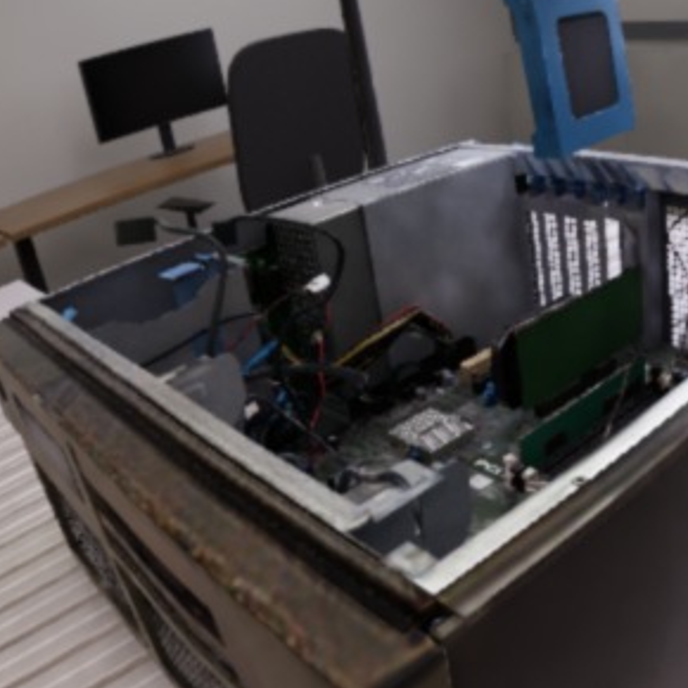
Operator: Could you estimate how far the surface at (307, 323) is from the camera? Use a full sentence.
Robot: The depth of the surface at (307, 323) is 59 centimetres.
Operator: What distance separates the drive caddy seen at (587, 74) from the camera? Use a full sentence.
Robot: From where the picture was taken, the drive caddy seen at (587, 74) is about 51 centimetres away.
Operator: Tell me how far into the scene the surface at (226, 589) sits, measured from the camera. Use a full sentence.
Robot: The range from the camera to the surface at (226, 589) is 20 centimetres.
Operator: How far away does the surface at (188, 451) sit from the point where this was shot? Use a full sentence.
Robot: The camera sees the surface at (188, 451) at a depth of 27 centimetres.
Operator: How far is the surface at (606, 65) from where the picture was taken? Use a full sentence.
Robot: The image puts the surface at (606, 65) at a depth of 52 centimetres.
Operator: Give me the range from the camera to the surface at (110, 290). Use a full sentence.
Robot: The z-distance from the camera to the surface at (110, 290) is 53 centimetres.
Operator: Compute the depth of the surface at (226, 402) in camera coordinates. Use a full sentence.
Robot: The z-distance from the camera to the surface at (226, 402) is 37 centimetres.
